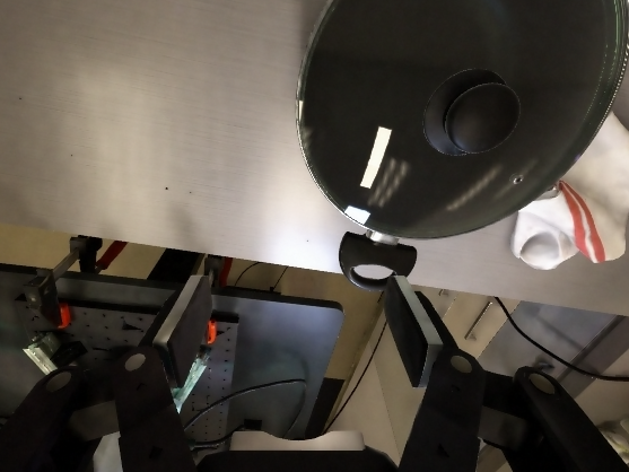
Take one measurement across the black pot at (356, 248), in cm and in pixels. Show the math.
Actual size ≈ 8.2 cm
Opposite edges: (338, 251), (410, 272)
Size in the image = √((410 - 338)² + (272 - 251)²) = 75 px
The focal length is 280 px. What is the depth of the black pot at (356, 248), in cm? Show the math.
Distance = focal length × actual size / size in the image = 280 × 8.2 / 75 = 30.6 cm
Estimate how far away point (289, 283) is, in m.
1.645
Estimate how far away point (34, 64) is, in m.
0.303
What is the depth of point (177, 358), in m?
0.093
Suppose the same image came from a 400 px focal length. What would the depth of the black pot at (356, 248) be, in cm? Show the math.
Distance = focal length × actual size / size in the image = 400 × 8.2 / 75 = 43.7 cm
